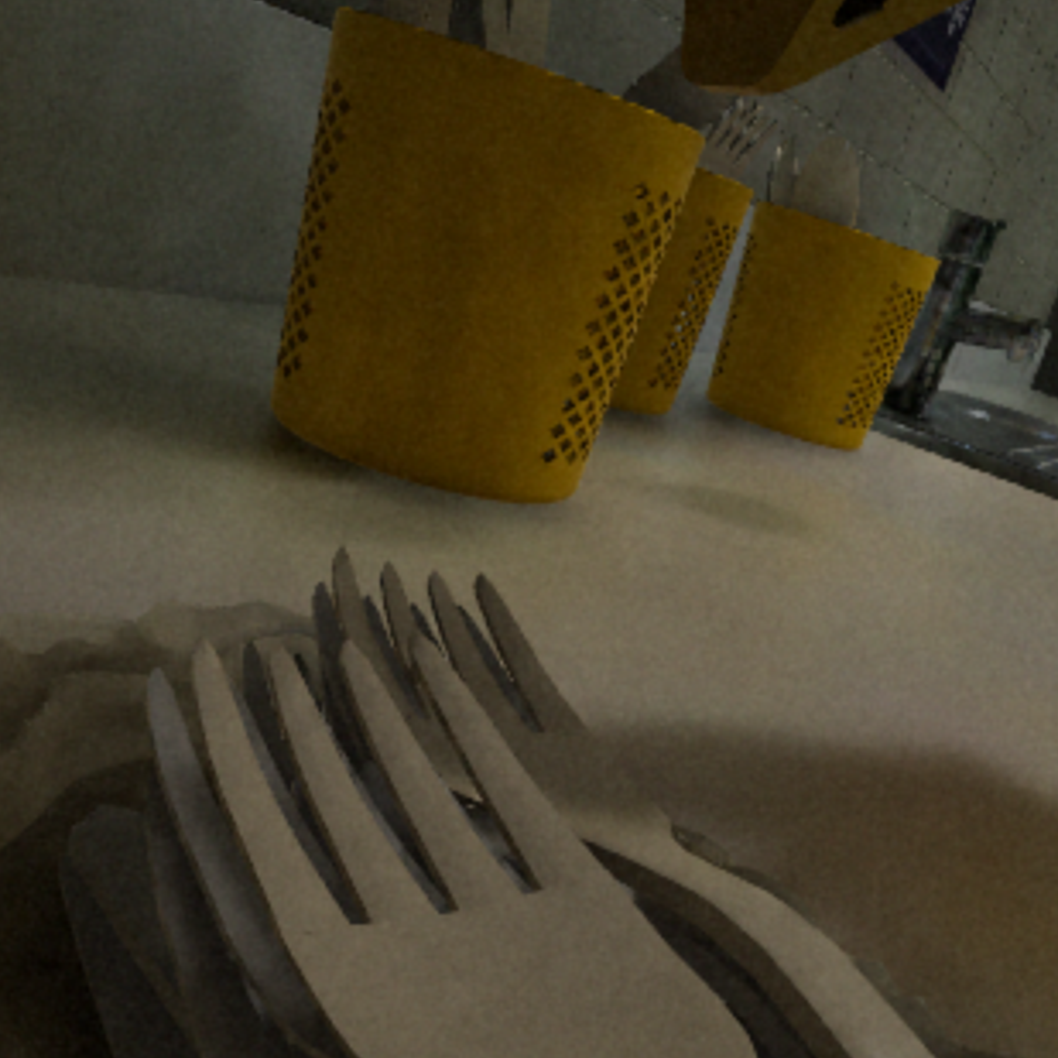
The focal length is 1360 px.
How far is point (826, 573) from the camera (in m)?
0.40
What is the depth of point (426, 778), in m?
0.10
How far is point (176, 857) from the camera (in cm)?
9.4
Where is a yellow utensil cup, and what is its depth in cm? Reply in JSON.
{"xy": [498, 279], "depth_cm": 31.9}
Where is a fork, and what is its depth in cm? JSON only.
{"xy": [621, 1049], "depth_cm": 7.8}
